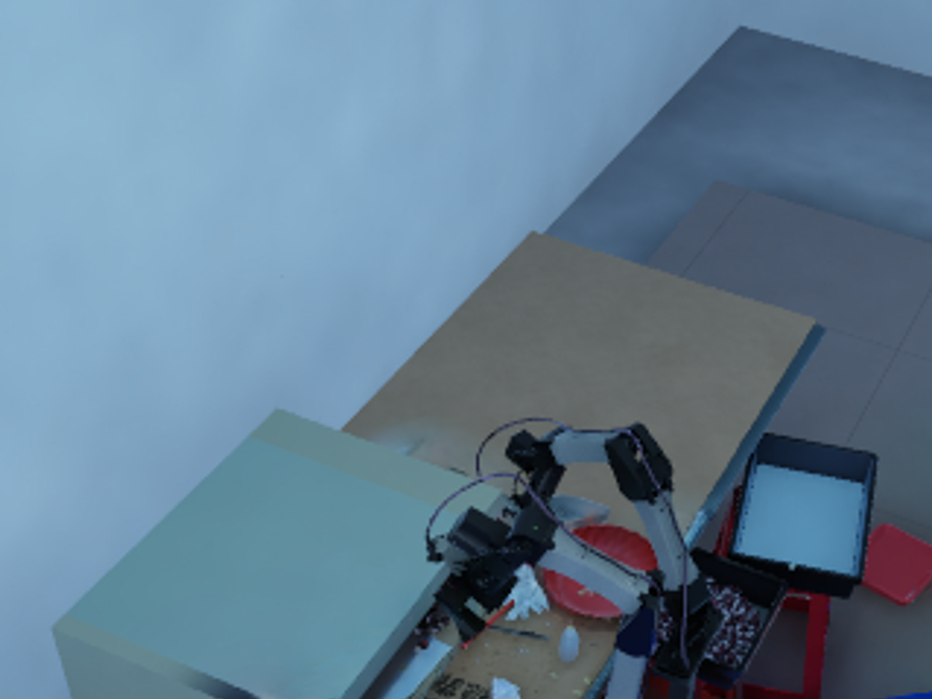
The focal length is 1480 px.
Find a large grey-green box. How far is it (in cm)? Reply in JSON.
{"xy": [284, 630], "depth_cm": 253.8}
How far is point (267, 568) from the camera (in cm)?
263.9
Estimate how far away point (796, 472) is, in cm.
374.3
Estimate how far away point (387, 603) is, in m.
2.60
